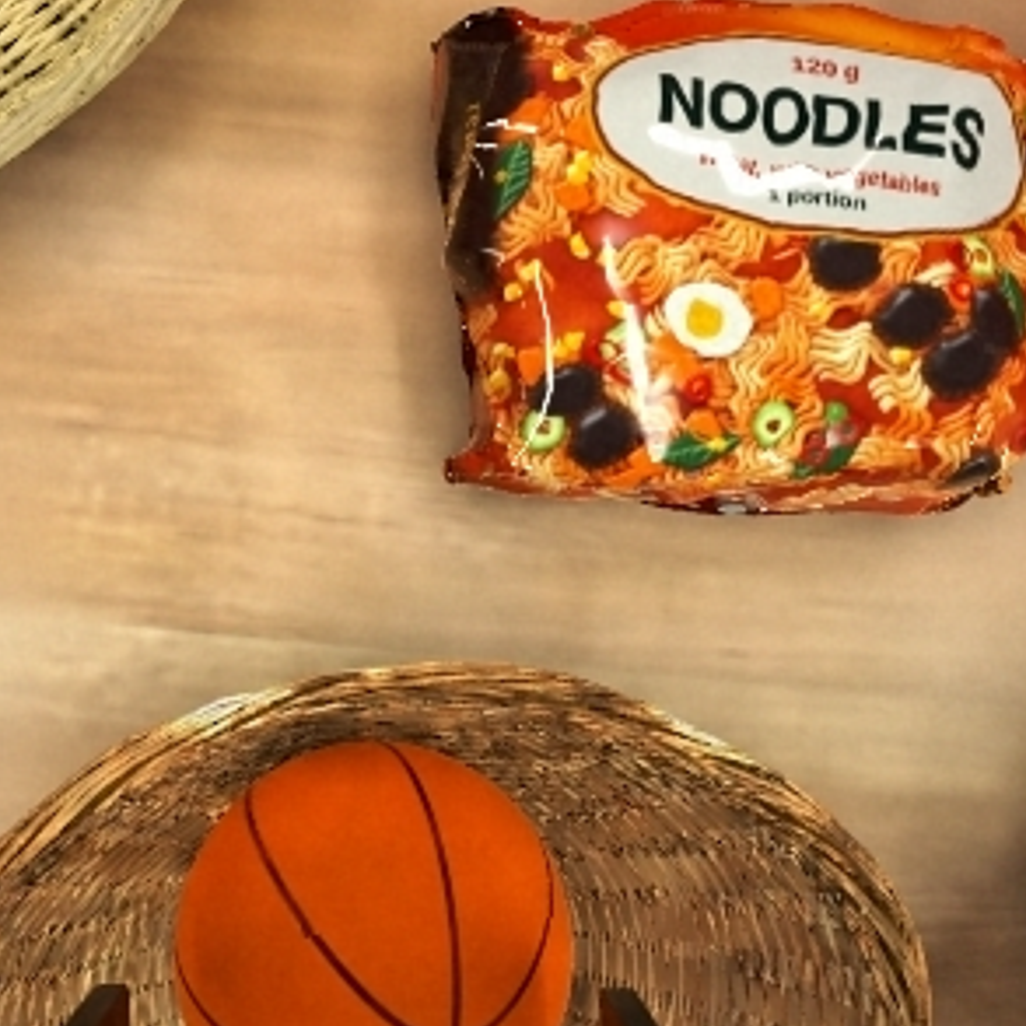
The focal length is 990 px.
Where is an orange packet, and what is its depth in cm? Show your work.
Position in the image: (751, 250)
Opposite edges: (769, 3), (782, 514)
Apparent size = sqrt((782 - 769)^2 + (514 - 3)^2) = 511 px
Physical size ≈ 12.6 cm
Distance = focal length * physical size / apparent size = 990 * 12.6 / 511 = 24.4 cm
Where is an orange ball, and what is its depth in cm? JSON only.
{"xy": [369, 999], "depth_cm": 18.1}
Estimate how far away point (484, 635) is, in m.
0.275
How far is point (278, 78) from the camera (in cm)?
28.2
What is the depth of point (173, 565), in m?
0.276
